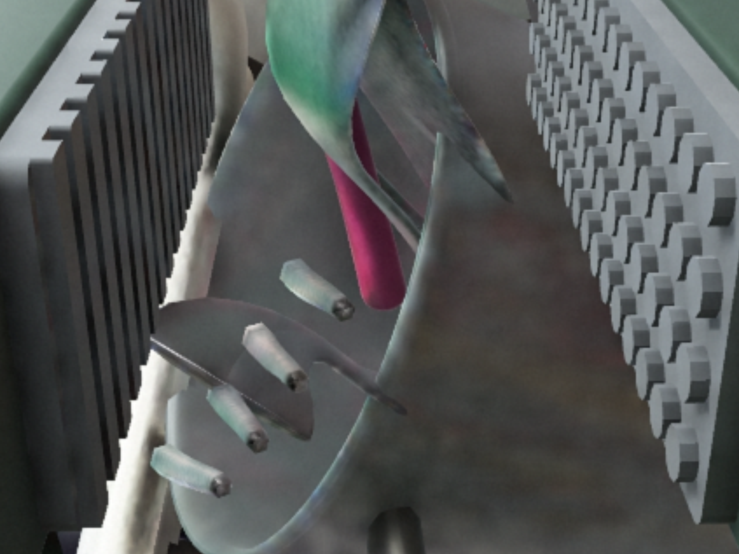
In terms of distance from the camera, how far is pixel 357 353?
0.875 ft

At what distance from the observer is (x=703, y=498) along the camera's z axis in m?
0.066

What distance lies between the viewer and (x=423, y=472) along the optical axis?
0.175 meters

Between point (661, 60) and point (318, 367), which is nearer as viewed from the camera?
point (661, 60)

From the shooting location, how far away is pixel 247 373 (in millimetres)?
135

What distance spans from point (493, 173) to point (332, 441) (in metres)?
0.105

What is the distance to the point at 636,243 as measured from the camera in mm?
76

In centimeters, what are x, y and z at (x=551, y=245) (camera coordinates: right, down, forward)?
(2.5, -0.4, 17.2)

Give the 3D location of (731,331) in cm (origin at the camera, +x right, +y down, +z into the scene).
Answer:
(1.8, 0.3, 6.1)

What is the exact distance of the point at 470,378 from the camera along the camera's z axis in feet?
0.556

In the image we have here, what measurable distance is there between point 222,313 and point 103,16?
0.220 feet

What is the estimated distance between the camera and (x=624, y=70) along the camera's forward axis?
0.079 metres

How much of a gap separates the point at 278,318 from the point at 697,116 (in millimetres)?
87

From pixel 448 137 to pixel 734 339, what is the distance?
0.105 m

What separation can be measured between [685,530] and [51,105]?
15.8 cm

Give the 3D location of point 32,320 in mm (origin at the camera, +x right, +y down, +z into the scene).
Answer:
(-16, 2, 61)

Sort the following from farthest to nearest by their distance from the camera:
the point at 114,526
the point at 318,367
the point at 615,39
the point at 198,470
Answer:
the point at 318,367 → the point at 114,526 → the point at 198,470 → the point at 615,39

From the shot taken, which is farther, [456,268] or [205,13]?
[456,268]

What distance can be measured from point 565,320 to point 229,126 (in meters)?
0.107

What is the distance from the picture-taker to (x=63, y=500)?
0.215 ft

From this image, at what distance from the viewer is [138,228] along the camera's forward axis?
0.080 meters

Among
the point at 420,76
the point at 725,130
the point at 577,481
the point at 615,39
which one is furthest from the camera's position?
the point at 577,481

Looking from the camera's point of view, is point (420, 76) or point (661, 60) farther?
point (420, 76)
